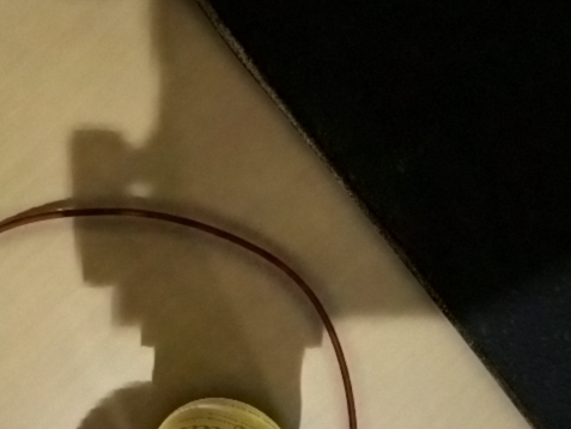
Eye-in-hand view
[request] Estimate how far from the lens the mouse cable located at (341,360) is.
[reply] around 21.3 centimeters
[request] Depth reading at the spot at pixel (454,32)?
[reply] around 22.5 centimeters
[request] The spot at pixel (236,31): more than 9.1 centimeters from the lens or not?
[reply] yes
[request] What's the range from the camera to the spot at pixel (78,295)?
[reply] around 19.6 centimeters
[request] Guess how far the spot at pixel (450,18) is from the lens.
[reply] around 22.5 centimeters
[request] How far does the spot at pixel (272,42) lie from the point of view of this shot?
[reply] around 21.1 centimeters
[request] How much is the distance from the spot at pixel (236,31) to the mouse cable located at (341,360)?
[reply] around 14.7 centimeters
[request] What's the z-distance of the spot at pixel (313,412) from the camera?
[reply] around 21.4 centimeters
